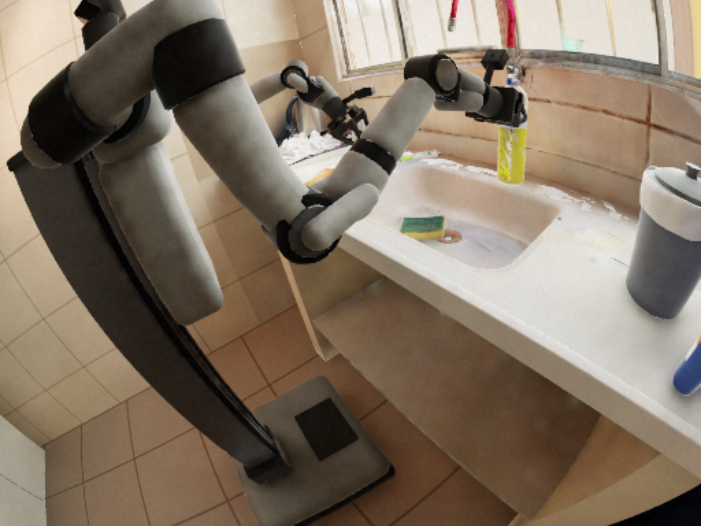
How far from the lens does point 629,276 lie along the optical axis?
297 millimetres

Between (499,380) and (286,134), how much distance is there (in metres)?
1.356

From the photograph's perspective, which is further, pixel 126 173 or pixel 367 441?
pixel 367 441

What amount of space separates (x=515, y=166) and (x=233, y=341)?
159.2cm

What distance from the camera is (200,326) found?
1.452 m

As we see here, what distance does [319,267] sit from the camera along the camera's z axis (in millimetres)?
1153

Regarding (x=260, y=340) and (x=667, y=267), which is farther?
(x=260, y=340)

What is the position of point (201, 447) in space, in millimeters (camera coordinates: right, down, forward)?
(-659, 817, 1059)

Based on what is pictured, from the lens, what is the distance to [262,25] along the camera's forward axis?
3.370ft

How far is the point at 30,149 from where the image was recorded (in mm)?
163

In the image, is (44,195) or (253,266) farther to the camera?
(253,266)

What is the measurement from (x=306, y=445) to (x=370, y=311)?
1.914 feet

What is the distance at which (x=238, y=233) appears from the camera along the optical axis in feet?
4.594

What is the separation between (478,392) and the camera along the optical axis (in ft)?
2.720

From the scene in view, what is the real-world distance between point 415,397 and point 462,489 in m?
0.414

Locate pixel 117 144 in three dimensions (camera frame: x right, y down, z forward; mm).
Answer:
(-278, -141, 266)

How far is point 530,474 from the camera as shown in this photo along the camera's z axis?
57.0cm

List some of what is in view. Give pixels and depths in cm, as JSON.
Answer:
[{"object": "grey lidded container", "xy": [677, 269], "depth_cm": 20.5}, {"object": "yellow dish soap bottle", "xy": [507, 134], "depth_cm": 50.4}]
